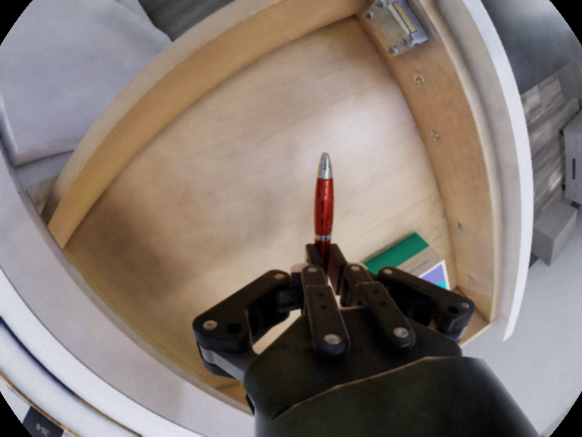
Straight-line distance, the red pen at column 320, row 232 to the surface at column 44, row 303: 0.179 m.
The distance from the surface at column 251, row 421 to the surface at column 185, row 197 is 0.222 m.
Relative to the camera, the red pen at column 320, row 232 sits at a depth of 0.151 m.
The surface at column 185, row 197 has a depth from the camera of 0.203 m.
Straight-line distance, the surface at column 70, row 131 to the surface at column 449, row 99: 0.301 m.
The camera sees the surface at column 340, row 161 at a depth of 0.197 m.
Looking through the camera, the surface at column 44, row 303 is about 0.069 m away.
